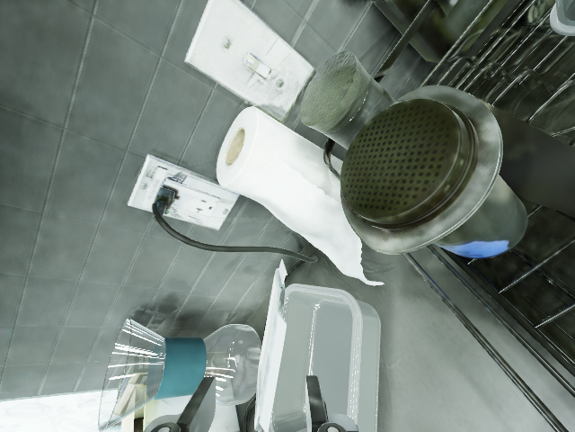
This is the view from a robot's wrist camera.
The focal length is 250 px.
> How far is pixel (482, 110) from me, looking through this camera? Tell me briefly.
Estimated at 115 millimetres.
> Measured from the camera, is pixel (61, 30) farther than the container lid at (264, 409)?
No.
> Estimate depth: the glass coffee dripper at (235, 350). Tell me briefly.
It's about 410 millimetres away.
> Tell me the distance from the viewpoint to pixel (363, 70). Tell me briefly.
172 millimetres from the camera.
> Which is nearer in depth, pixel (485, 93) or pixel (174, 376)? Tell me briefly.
pixel (485, 93)
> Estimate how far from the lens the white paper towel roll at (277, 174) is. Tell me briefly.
The camera is 227 millimetres from the white paper towel roll at (277, 174).
